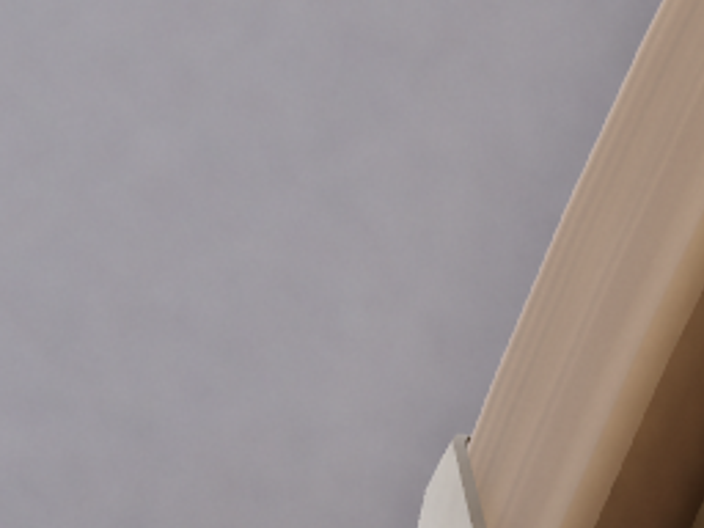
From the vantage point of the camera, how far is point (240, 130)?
0.12 metres

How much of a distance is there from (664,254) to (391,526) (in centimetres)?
8.3

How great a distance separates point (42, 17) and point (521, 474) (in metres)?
0.07

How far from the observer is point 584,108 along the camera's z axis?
0.12m

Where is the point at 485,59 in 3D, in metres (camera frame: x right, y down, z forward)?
(0.007, -0.011, 0.118)

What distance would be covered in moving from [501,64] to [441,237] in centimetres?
1.0

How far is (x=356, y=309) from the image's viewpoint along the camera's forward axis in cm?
12.1

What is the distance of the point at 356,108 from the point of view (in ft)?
0.39

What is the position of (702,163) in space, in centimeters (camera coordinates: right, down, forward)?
(0.7, -0.2, 4.4)

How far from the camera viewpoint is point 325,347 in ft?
0.40

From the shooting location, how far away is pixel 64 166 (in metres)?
0.12

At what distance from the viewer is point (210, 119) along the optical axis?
4.59 inches

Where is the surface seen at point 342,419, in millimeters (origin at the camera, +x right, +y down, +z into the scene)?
(-1, 9, 123)

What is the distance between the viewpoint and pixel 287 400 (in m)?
0.12

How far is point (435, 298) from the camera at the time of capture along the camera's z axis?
12.1 centimetres
